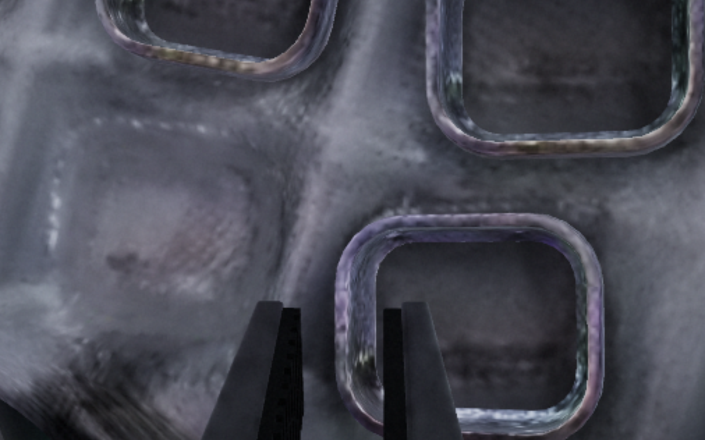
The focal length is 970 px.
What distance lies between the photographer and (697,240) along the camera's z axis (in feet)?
0.536

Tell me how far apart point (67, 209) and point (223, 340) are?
46 millimetres

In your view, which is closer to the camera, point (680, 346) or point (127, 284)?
point (680, 346)

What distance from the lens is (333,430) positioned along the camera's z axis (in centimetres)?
18.5

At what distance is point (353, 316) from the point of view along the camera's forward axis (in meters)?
0.185

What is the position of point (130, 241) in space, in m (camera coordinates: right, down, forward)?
(-0.048, 0.005, 0.210)

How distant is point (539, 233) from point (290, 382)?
0.060m

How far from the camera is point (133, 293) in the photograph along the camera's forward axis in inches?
8.20

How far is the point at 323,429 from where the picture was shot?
7.26 inches

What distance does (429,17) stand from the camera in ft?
0.583

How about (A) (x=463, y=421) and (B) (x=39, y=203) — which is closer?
(A) (x=463, y=421)

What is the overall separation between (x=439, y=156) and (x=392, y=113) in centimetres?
1.3

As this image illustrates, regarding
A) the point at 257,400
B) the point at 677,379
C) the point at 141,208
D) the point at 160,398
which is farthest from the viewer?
the point at 141,208

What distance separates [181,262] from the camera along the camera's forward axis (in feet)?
0.675

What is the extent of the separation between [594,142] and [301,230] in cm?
5.7

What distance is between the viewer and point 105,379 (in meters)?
0.194

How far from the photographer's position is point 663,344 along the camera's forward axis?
0.165 metres

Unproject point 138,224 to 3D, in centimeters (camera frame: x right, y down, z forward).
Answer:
(-4.6, 0.1, 20.9)

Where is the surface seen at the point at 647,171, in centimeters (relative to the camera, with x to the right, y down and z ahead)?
(5.3, -0.9, 17.4)

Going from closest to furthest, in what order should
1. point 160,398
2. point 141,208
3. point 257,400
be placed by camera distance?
point 257,400
point 160,398
point 141,208

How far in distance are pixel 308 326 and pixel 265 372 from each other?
4.5 centimetres

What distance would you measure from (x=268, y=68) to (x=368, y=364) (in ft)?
0.198

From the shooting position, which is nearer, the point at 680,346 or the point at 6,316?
the point at 680,346
